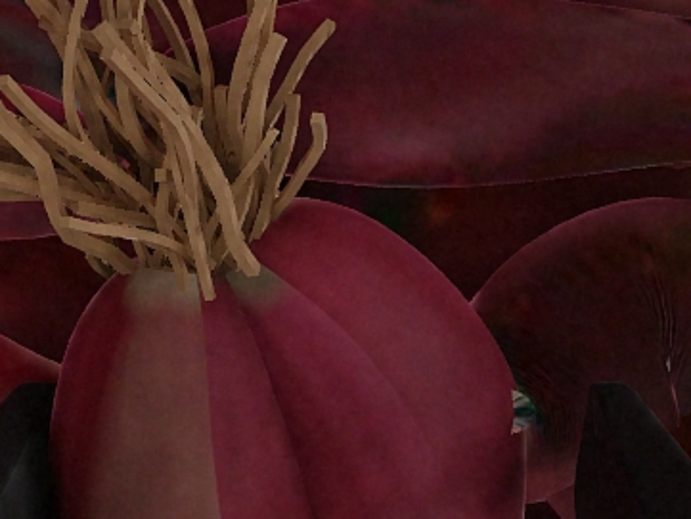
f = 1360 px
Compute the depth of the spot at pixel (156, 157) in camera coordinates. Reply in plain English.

10.1 cm, roughly.

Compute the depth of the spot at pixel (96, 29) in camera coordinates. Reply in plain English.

8.9 cm, roughly.

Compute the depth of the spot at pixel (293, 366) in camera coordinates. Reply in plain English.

10.1 cm, roughly.

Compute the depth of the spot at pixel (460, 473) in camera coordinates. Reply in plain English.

10.4 cm, roughly.

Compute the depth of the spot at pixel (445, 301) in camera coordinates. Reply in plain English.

10.6 cm, roughly.

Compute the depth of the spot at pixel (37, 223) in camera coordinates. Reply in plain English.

12.7 cm, roughly.

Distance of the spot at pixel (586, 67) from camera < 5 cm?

nope

